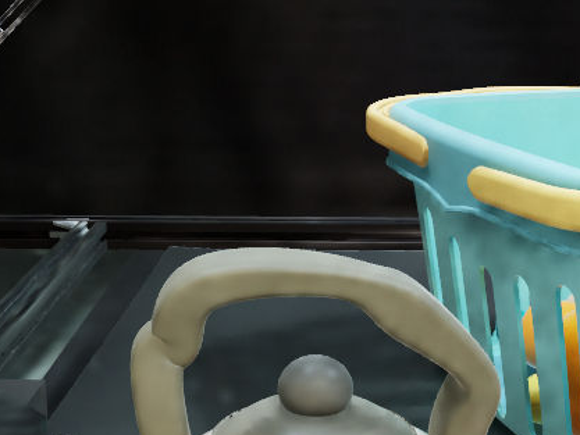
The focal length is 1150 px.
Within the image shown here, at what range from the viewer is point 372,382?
0.548 m

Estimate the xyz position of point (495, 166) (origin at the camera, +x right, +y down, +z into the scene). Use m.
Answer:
(0.074, -0.018, 0.415)

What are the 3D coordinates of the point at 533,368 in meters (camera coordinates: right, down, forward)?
(0.118, 0.074, 0.557)

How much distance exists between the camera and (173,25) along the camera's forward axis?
78.4 cm

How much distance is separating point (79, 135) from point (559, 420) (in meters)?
0.468

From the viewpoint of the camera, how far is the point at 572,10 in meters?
0.768

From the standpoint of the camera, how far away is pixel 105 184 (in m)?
0.812

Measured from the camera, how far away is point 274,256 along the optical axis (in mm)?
302

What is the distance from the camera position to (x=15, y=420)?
41.9cm

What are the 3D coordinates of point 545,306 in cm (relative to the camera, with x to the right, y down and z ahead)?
(9.4, 3.3, 42.2)

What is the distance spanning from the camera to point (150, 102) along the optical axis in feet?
2.615

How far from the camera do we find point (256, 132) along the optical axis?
2.618 feet

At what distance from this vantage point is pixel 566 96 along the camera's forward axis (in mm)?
585
